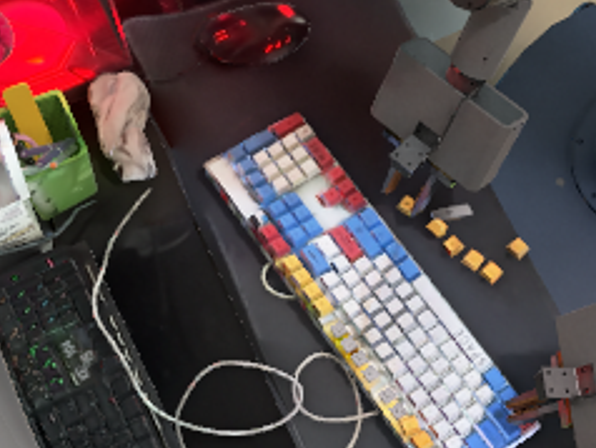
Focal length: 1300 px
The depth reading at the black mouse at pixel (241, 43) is 1.43 m.
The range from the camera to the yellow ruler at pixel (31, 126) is 1.36 m.
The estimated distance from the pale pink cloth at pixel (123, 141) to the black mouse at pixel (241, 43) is 0.17 m.
